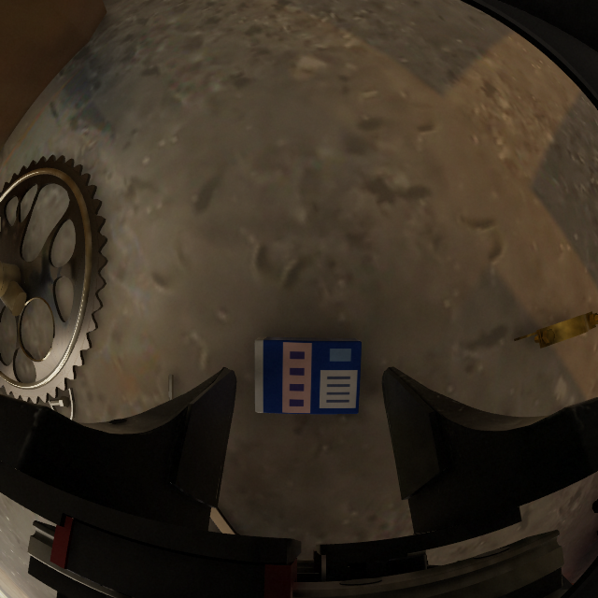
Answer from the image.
Compared with the jaws, is the bicycle chainring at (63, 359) on the left or the right? Answer in a sentence.
The lateral correction needed for the bicycle chainring is to the left.
Compared with the jaws, is pixel (19, 245) on the left or the right? Answer in a sentence.
The lateral correction needed for pixel (19, 245) is to the left.
Compared with the jaws, is the small blue box at (329, 363) on the left or the right? Answer in a sentence.
The lateral correction needed for the small blue box at (329, 363) is to the right.
Compared with the jaws, is the brass clamp on the left or the right? Answer in a sentence.
The lateral correction needed for the brass clamp is to the right.
Compared with the jaws, is pixel (14, 181) on the left or the right? Answer in a sentence.
The lateral correction needed for pixel (14, 181) is to the left.
Compared with the jaws, is pixel (66, 59) on the left or the right? Answer in a sentence.
The lateral correction needed for pixel (66, 59) is to the left.
